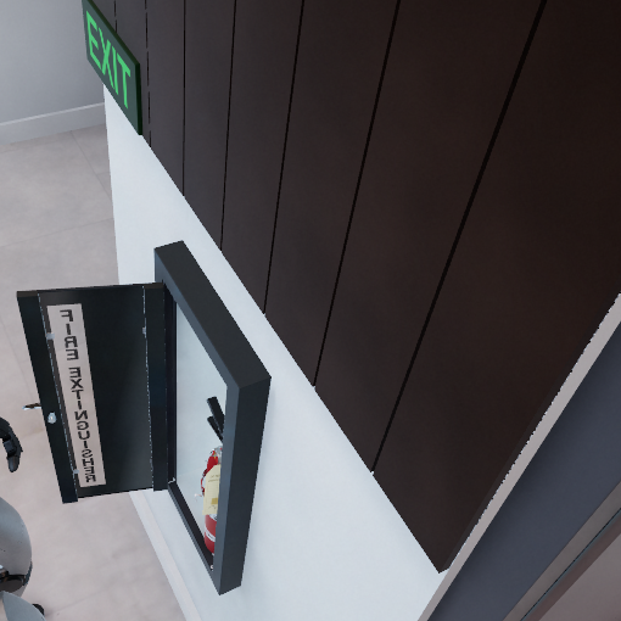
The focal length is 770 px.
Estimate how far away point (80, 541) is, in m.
2.27
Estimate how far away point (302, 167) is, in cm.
74.8
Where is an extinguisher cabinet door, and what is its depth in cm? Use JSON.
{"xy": [118, 392], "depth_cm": 136.4}
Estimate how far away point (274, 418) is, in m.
1.07
